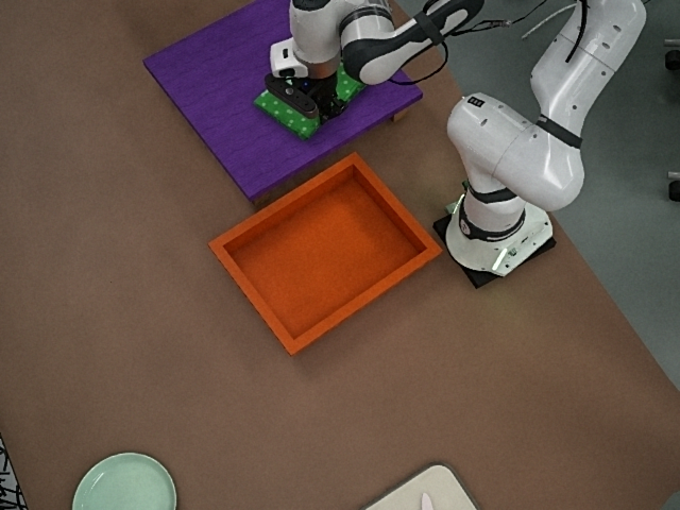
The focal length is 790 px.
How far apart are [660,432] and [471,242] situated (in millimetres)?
506

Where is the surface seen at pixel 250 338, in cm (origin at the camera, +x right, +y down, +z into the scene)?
(-17.9, 16.6, 157.8)

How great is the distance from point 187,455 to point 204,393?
0.393ft

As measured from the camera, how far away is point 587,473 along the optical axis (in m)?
1.471

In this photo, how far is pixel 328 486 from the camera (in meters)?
1.455

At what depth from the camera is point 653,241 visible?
249.5 cm

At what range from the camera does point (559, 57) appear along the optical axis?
49.27 inches

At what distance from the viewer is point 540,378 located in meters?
1.550

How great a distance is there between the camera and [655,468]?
4.847ft

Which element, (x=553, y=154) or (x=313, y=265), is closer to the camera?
(x=553, y=154)

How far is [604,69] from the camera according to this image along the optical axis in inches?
48.92

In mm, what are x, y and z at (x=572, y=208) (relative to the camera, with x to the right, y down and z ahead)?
(744, -148, 2544)

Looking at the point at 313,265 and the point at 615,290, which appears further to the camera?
the point at 615,290

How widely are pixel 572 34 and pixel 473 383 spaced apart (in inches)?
26.56

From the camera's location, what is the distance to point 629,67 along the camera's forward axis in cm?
279.6

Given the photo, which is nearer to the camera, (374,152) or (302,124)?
(302,124)

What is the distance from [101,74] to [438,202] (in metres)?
0.842
